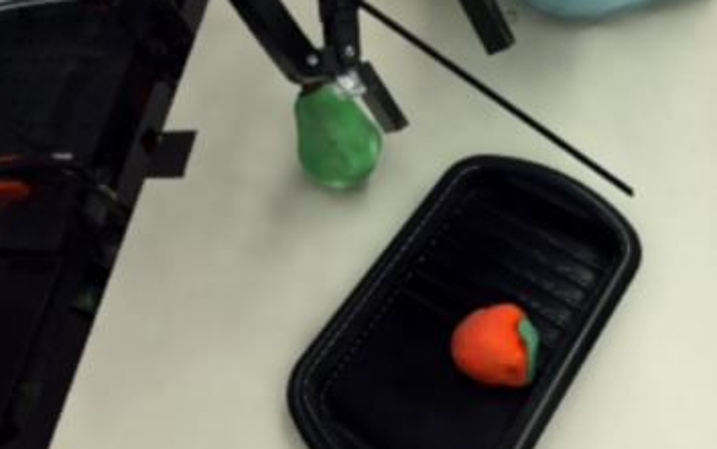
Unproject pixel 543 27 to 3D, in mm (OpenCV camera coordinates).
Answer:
(170, -179, 503)

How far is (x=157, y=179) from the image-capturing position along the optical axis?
504 millimetres

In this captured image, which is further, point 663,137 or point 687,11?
point 687,11

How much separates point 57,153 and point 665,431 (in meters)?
0.47

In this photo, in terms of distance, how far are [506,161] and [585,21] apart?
0.633ft

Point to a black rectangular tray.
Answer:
(433, 427)

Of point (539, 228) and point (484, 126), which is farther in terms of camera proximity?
point (484, 126)

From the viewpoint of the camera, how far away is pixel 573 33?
0.49 metres

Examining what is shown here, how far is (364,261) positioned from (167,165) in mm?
202

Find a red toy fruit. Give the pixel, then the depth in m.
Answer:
(502,342), 0.318 m

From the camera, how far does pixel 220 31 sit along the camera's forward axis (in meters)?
0.58

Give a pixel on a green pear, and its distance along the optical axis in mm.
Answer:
(334, 157), 421 mm

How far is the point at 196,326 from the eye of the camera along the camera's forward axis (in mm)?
426

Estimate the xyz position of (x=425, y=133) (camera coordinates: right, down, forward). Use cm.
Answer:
(5.9, -7.6, 47.1)

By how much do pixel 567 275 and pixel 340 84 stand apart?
212 millimetres

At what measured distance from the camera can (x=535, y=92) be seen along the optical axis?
469 mm

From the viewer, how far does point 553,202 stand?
38.8cm

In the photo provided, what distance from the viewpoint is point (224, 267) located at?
1.465 ft

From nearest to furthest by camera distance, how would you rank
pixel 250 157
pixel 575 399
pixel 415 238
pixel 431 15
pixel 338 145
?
pixel 575 399, pixel 415 238, pixel 338 145, pixel 250 157, pixel 431 15

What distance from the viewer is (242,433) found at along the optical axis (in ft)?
1.24
